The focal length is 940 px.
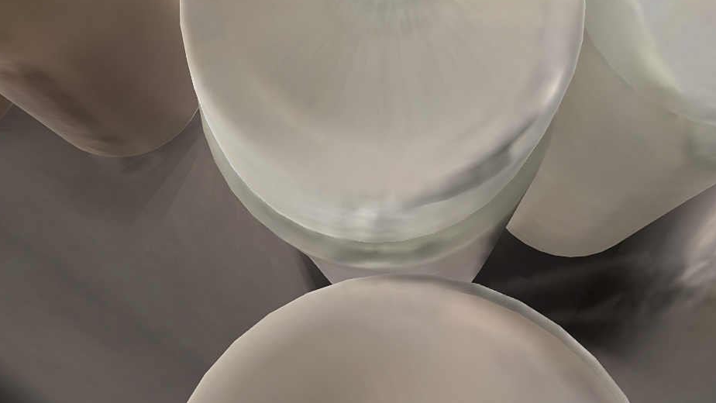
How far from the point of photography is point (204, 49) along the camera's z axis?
102 mm

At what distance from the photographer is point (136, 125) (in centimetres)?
23.4

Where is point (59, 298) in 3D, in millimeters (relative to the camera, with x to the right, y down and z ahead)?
(-79, 26, 246)

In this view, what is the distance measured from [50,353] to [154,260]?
59mm

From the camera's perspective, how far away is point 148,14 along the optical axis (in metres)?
0.20

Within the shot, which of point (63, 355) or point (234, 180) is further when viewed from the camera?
point (63, 355)

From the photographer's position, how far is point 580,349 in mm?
85

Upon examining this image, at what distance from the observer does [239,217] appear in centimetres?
25.6

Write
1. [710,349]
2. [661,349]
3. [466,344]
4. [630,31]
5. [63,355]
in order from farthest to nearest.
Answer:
[63,355] > [661,349] > [710,349] > [630,31] > [466,344]

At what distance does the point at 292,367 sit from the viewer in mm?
86

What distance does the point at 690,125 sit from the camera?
12.6 cm

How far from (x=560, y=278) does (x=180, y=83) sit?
0.11 meters

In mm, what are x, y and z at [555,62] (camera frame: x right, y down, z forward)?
(21, -15, 101)

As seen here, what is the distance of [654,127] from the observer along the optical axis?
5.12 inches

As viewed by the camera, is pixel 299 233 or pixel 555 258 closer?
pixel 299 233

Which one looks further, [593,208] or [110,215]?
[110,215]

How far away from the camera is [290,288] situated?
0.25 metres

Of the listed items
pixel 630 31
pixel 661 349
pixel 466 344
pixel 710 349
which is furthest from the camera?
pixel 661 349

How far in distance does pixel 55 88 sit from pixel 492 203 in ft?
0.37

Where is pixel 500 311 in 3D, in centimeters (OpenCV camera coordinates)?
(1.3, 1.0, 8.5)

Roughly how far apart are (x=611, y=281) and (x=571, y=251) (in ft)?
0.06

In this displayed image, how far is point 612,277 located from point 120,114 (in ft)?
0.43
